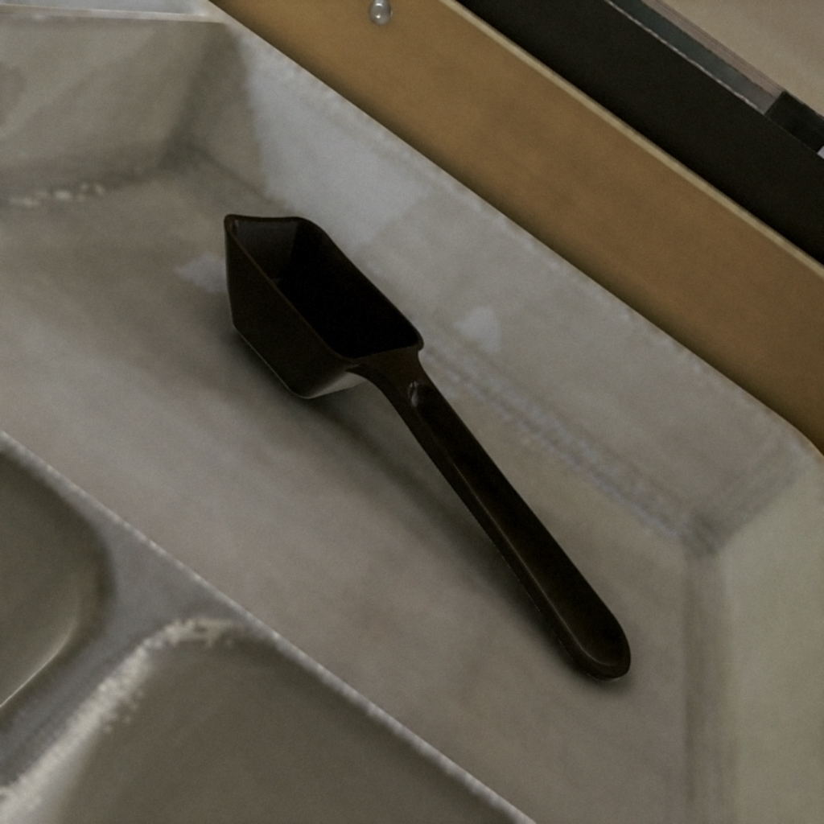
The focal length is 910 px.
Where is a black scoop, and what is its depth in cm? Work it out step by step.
Position in the image: (306, 323)
Edge pixels: (223, 222), (630, 653)
Span in pixels = sqrt((630 - 223)^2 + (653 - 222)^2) = 593 px
Physical span ≈ 14.9 cm
Distance = focal length * physical span / span in pixels = 910 * 14.9 / 593 = 22.9 cm
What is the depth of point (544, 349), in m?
0.30
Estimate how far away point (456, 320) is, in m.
0.30
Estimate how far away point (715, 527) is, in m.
0.30
